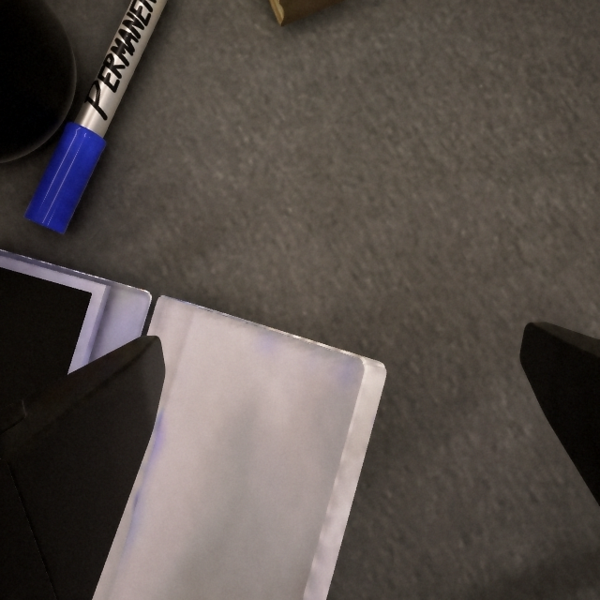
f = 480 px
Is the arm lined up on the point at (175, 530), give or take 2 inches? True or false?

False.

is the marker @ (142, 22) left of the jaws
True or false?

True.

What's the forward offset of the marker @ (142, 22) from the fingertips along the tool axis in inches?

5.3 inches.

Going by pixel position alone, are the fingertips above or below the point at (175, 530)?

Above.

